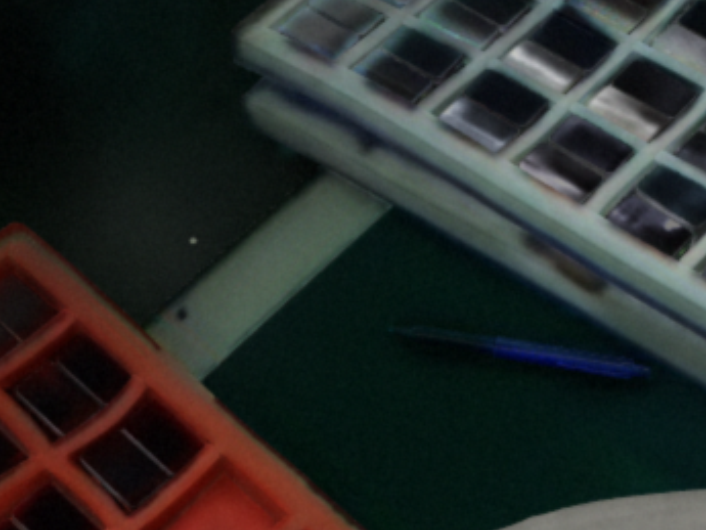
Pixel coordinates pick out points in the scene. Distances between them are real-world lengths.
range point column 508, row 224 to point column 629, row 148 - 7.7 cm
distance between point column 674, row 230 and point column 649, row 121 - 7.5 cm
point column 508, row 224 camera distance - 95.9 cm
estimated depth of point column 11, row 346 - 93.3 cm
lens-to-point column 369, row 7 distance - 103.0 cm
